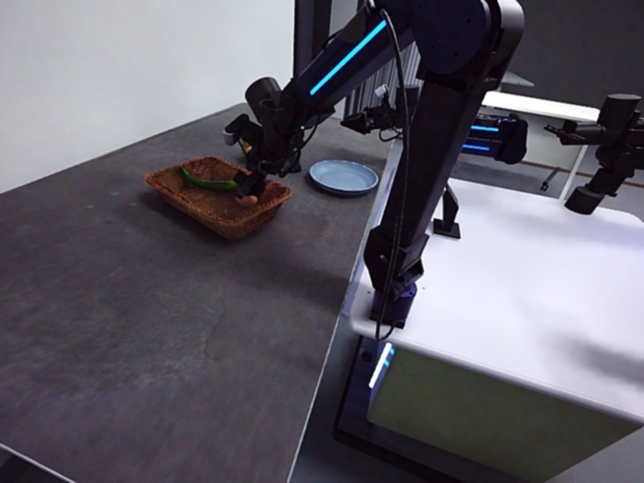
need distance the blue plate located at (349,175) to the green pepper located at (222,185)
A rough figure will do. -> Close to 38 cm.
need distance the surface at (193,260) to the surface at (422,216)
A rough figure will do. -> Close to 41 cm.
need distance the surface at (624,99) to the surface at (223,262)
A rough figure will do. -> Close to 96 cm.
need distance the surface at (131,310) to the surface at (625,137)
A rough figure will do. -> Close to 112 cm.
